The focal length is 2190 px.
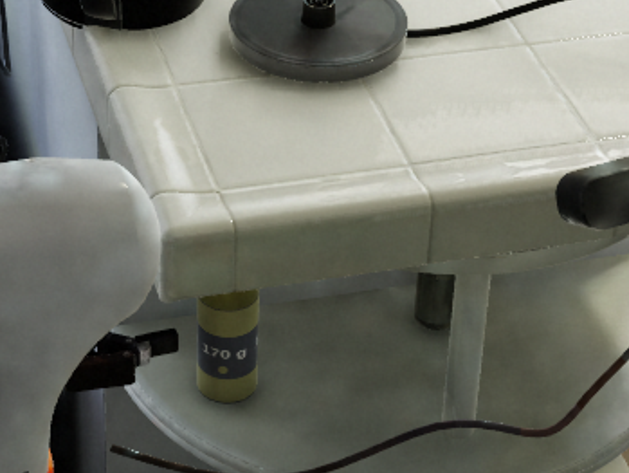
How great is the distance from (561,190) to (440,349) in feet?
2.797

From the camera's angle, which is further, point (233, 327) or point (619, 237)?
point (233, 327)

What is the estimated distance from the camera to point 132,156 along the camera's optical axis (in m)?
1.704

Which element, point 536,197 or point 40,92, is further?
point 40,92

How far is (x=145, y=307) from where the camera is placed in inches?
80.25

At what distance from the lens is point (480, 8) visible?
75.13 inches

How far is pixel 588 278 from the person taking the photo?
2.128 metres

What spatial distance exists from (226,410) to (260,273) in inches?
12.78

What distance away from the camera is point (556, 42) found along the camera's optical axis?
1867 millimetres

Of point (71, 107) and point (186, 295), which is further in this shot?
point (71, 107)

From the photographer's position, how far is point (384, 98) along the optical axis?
1784 millimetres

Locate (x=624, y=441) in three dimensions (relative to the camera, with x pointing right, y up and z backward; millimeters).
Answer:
(276, -182, -1944)

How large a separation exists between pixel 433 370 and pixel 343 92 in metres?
0.336

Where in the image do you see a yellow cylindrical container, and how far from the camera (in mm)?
[233,338], 1910 mm

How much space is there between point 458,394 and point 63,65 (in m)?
0.499

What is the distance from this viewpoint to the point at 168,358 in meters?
2.006

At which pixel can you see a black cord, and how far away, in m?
[449, 31], 1.868 m

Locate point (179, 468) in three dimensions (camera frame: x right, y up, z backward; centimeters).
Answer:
(-7.9, -13.5, -127.6)

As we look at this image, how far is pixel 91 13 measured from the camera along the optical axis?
1.828m
